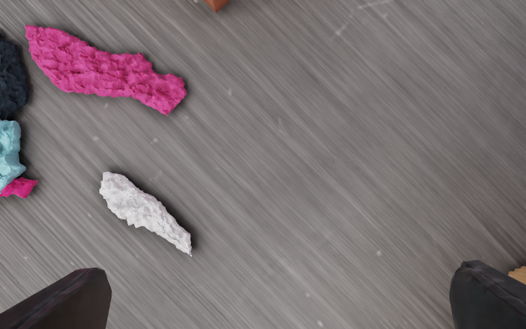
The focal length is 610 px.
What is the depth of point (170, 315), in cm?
42.9
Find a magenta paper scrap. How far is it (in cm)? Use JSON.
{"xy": [22, 191], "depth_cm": 42.1}
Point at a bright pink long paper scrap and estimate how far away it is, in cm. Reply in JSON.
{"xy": [86, 68], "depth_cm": 42.4}
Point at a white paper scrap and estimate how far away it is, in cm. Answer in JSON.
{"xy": [134, 203], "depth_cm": 42.1}
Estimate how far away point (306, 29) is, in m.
0.439
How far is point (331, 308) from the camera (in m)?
0.428
